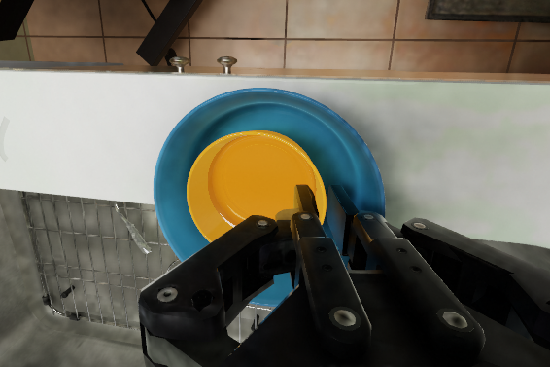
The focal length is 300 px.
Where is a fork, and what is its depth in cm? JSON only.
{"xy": [143, 243], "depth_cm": 49.0}
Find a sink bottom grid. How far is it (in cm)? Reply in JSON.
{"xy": [48, 300], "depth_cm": 58.3}
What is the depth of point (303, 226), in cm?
11.6
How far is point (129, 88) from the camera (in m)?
0.19
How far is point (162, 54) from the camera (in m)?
0.97
